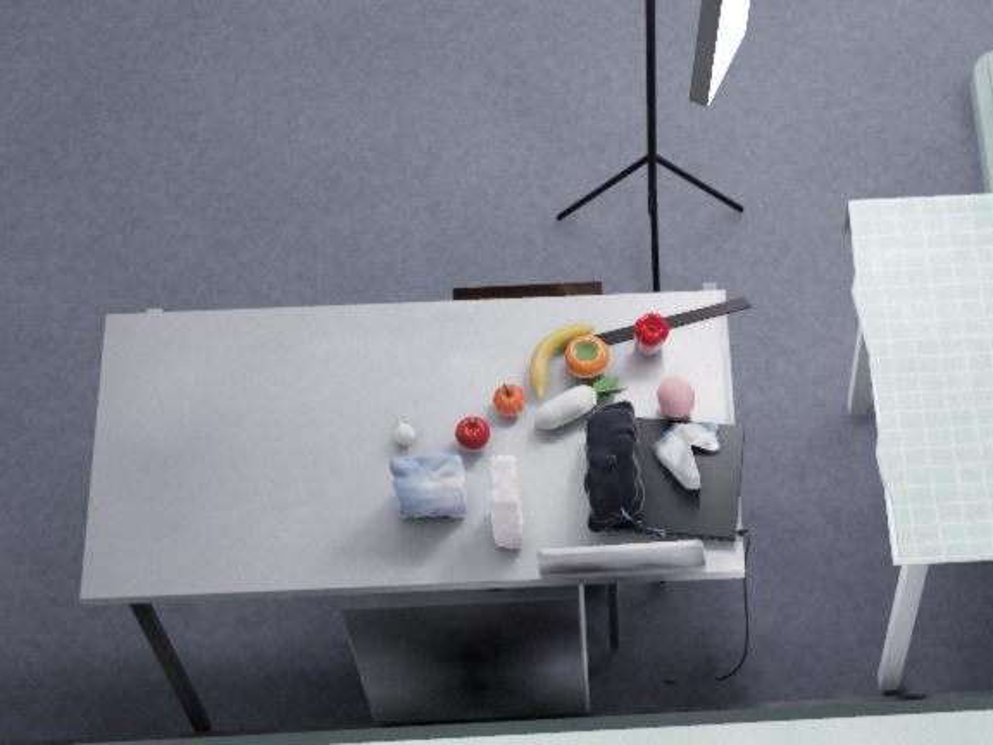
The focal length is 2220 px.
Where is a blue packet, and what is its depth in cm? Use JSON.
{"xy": [424, 483], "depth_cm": 397.6}
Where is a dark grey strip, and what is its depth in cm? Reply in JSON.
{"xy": [731, 307], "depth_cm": 428.5}
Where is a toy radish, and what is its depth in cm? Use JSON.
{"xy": [557, 411], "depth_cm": 412.1}
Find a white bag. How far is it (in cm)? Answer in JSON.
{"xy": [505, 475], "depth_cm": 391.3}
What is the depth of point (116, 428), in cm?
416.2
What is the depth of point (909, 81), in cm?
546.7
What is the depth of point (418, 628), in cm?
414.5
